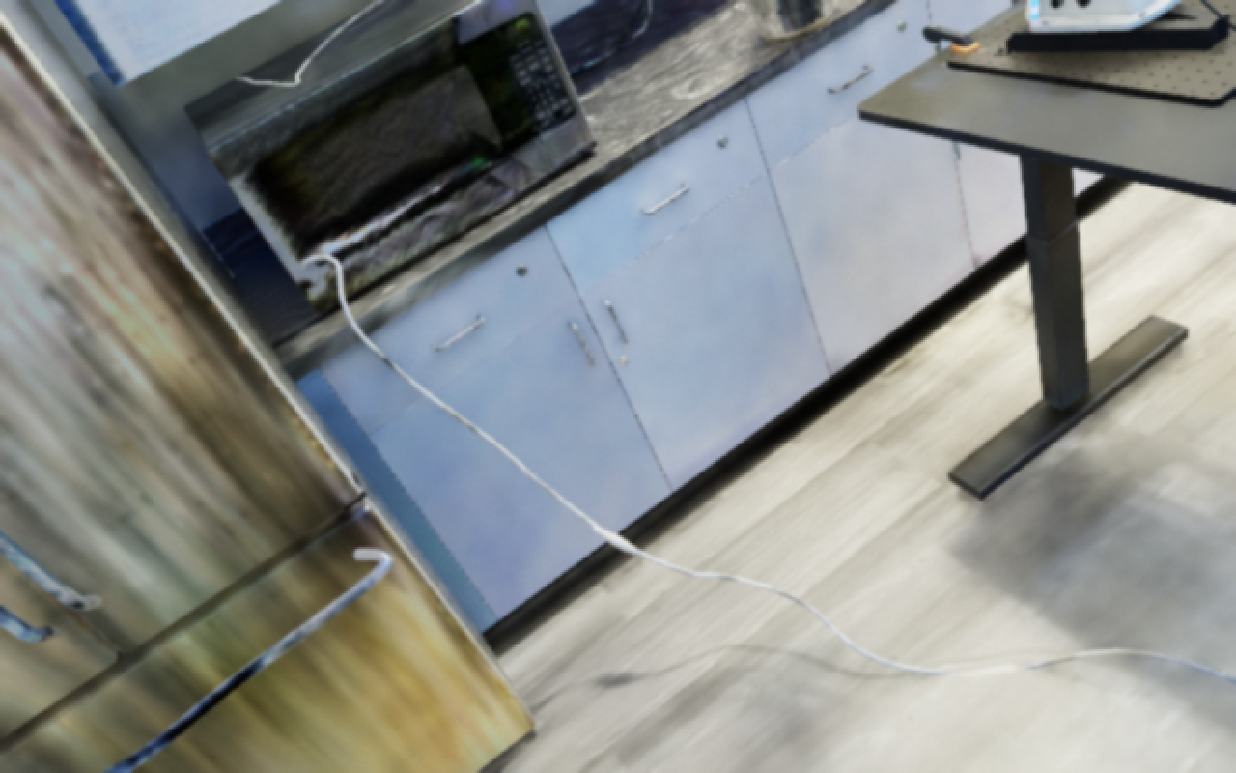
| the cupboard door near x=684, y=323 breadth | 0.5 m. |
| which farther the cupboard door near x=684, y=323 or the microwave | The cupboard door. |
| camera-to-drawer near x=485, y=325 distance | 1.8 m. |
